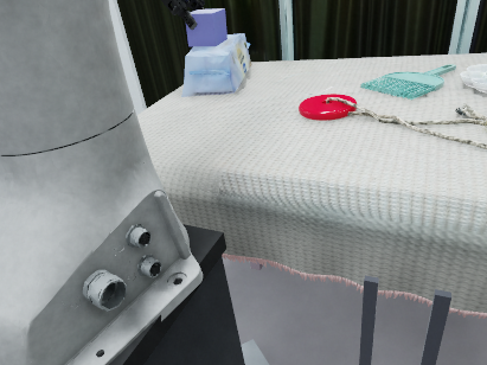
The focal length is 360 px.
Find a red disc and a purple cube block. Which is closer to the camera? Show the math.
Red disc: at (306, 108), depth ≈ 61.2 cm
Purple cube block: at (211, 27), depth ≈ 81.6 cm
Depths: 61.2 < 81.6
Closer: red disc
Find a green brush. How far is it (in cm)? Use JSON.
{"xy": [418, 88], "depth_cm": 63.3}
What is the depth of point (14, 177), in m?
0.240
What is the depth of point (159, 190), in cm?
28.0
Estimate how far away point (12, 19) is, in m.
0.193
